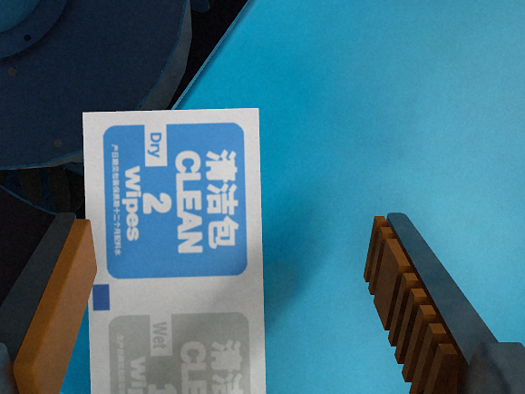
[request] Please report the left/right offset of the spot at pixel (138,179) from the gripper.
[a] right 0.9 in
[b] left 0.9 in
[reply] b
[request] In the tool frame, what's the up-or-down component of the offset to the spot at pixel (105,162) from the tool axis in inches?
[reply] Up 0.3 in
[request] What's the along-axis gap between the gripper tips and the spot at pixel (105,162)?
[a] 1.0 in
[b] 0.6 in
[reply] a
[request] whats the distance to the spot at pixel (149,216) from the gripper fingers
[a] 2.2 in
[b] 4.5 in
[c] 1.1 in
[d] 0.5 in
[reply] c
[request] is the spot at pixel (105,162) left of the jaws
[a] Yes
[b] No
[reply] a
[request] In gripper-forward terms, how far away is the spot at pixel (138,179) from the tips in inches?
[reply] 0.9 in
